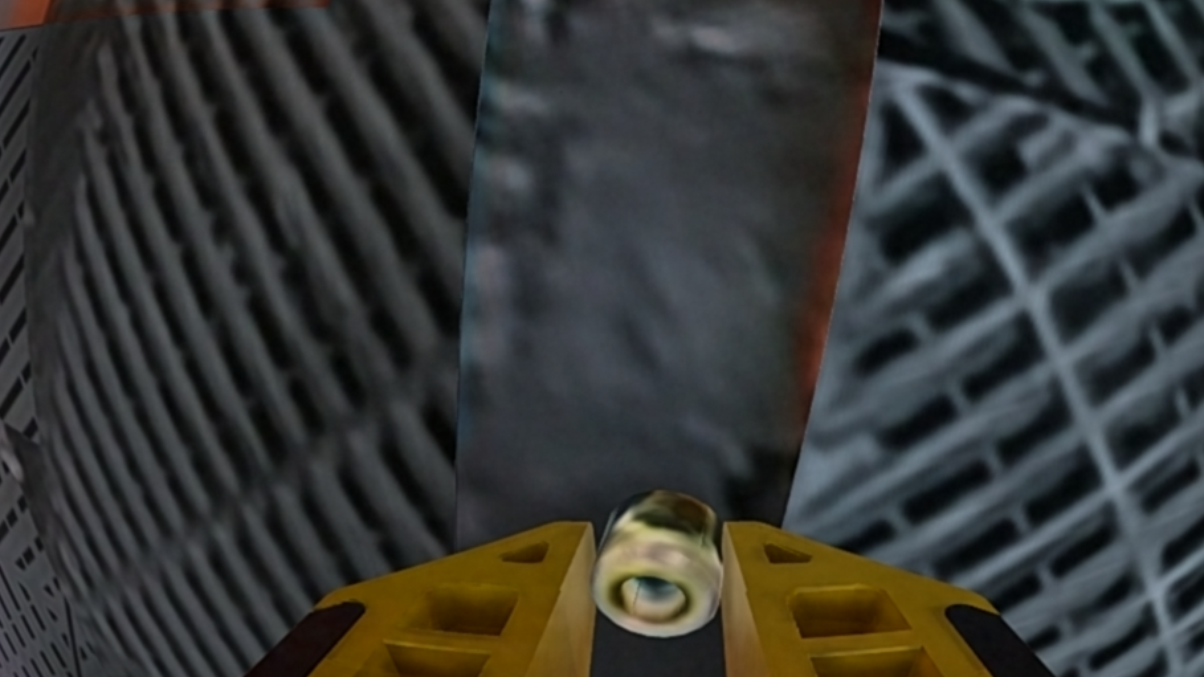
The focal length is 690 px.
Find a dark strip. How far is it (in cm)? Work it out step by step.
Position in the image: (628, 113)
Edges: (468, 194), (847, 236)
Size in the image = sqrt((847 - 468)^2 + (236 - 194)^2) = 381 px
Real size ≈ 6.4 cm
Depth = focal length * real size / size in the image = 690 * 6.4 / 381 = 11.6 cm
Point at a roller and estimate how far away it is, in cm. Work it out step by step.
Position in the image: (633, 587)
Edges: (600, 546), (721, 580)
Size in the image = sqrt((721 - 600)^2 + (580 - 546)^2) = 126 px
Real size ≈ 1.7 cm
Depth = focal length * real size / size in the image = 690 * 1.7 / 126 = 9.3 cm
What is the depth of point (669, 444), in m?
0.113
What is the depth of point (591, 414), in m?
0.114
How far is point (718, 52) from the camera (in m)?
0.107
